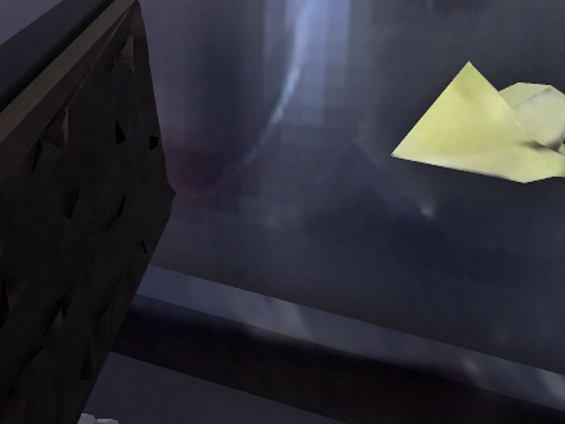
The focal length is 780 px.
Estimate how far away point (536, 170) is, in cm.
10.5
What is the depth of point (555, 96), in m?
0.102
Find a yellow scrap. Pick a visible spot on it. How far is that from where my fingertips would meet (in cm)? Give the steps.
Where the fingertips would meet: pixel (392, 106), depth ≈ 8.1 cm
Yellow scrap: pixel (475, 122), depth ≈ 10.5 cm
Ahead = object depth - fingertip depth = 10.5 - 8.1 = 2.4 cm
Right of the fingertips ≈ 1.1 cm
Down from the fingertips ≈ 0.2 cm
Total distance = sqrt(ahead^2 + right^2 + down^2) = sqrt(2.4^2 + 1.1^2 + 0.2^2) = 2.6 cm
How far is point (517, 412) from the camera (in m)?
0.109
